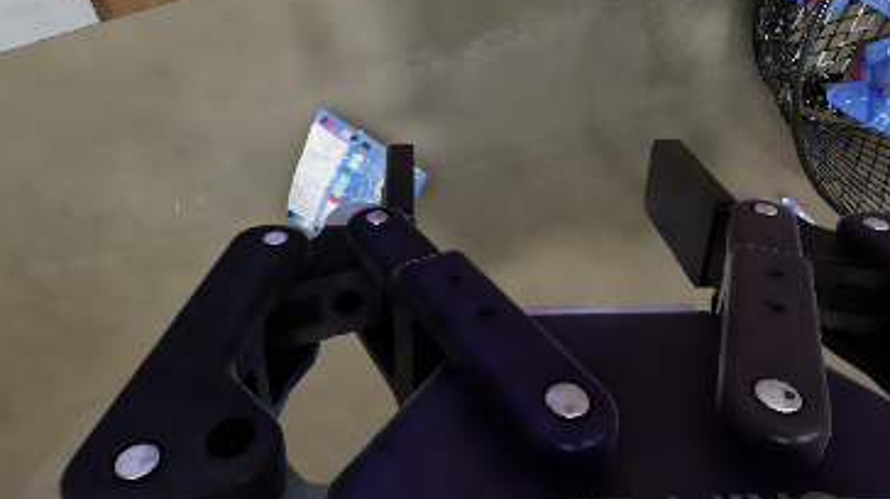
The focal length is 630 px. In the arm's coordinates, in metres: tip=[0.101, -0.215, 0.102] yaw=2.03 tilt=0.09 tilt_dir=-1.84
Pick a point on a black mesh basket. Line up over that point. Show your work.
Black mesh basket: pixel (795, 89)
Going straight down, the gripper lands at: (496, 38)
Offset right in the picture ≈ 0.110 m
Offset up in the picture ≈ 0.000 m
Picture right, in the arm's axes = (cos(yaw), sin(yaw)) = (cos(2.03), sin(2.03)) = (-0.443, 0.896)
Picture up, in the arm's axes = (-sin(yaw), cos(yaw)) = (-0.896, -0.443)
Move = offset right * picture right + offset up * picture up = 0.110 * (-0.443, 0.896) + 0.000 * (-0.896, -0.443) = (-0.049, 0.099) m
New position = tip + move = (0.101, -0.215) + (-0.049, 0.099) = (0.052, -0.116) m
Length of the move = sqrt((-0.049)^2 + 0.099^2) = 0.110 m
Lined up before moving (within 0.02 m)? 0.110 >= 0.02, so no
